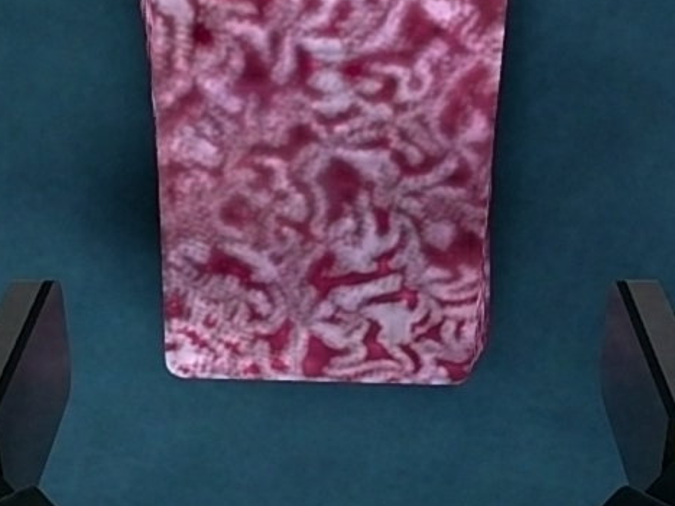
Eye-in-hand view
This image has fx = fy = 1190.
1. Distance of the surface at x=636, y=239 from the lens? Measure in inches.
9.0
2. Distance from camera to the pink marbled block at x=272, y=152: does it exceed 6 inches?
yep
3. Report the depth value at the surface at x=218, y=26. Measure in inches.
7.5
